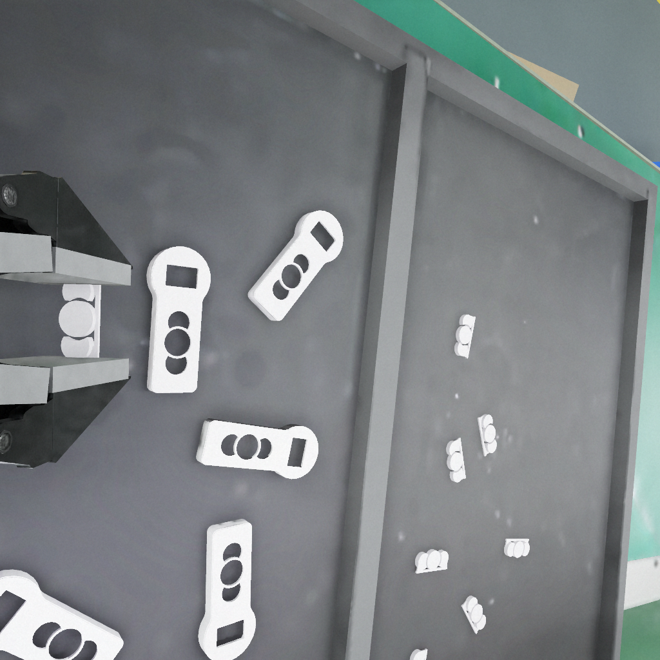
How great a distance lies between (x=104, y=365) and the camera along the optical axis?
0.146 meters

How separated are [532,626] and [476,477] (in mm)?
131

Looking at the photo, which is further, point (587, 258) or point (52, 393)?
point (587, 258)

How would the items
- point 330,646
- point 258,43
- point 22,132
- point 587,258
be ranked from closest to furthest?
point 22,132
point 258,43
point 330,646
point 587,258

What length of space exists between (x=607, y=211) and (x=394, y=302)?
24.6 cm

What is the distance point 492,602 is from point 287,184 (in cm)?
28.9

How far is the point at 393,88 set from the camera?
28.1 cm

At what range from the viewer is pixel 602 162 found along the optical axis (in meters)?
0.391

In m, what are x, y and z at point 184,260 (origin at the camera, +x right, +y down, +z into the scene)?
(-0.058, -0.027, 0.213)

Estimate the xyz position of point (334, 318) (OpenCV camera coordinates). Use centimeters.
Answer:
(0.2, -0.6, 26.5)

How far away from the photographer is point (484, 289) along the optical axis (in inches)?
13.09

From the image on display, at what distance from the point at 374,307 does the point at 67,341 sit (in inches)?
5.99

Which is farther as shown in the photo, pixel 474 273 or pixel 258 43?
pixel 474 273

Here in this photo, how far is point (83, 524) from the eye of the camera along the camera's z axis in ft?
0.654

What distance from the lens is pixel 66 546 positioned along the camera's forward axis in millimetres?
196

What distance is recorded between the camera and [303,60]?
25.1 cm

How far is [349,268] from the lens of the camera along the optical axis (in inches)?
10.62
